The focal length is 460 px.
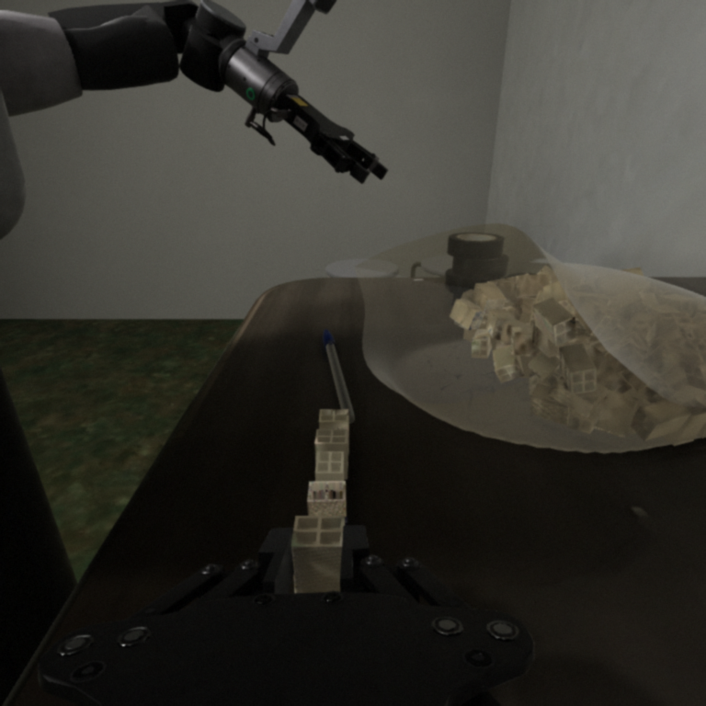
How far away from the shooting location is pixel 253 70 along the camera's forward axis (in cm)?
56.6

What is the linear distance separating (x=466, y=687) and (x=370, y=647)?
0.02 metres

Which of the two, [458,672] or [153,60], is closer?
[458,672]

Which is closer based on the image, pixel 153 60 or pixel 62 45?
pixel 62 45

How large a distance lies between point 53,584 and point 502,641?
312 mm

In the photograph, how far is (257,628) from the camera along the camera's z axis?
0.09 meters

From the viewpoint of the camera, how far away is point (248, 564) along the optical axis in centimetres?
12.6

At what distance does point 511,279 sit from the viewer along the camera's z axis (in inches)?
15.93

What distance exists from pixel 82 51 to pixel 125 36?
0.05m

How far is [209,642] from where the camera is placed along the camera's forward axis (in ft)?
0.28

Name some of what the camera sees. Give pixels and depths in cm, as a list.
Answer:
- blue capped clear pen [336, 380]: 34.6 cm

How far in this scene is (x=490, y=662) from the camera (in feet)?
0.25

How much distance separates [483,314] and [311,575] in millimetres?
290

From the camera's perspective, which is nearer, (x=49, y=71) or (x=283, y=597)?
(x=283, y=597)

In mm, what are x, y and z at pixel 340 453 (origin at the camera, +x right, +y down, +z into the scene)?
(-6, 52, 238)

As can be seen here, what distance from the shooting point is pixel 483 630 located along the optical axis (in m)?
0.09

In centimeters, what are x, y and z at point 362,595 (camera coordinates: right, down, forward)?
(0.2, 5.3, 10.1)

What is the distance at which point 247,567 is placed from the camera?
0.12m
